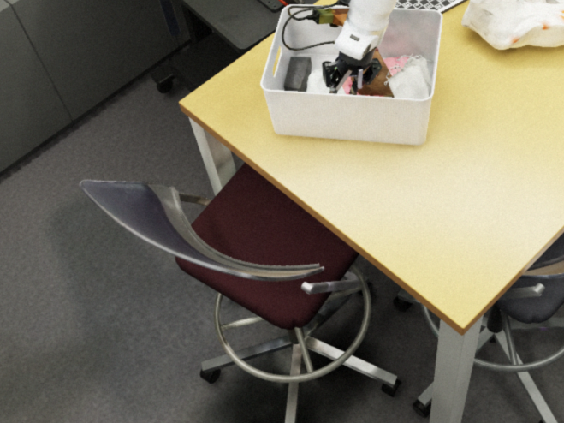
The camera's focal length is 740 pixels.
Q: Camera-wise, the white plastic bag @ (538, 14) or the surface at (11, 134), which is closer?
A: The white plastic bag @ (538, 14).
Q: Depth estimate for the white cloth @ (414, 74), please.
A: 1.70 m.
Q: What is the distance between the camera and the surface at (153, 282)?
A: 2.77 m.
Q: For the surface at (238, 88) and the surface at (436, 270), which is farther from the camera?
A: The surface at (238, 88).
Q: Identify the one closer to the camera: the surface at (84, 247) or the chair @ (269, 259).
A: The chair @ (269, 259).
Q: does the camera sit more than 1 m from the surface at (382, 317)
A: Yep.
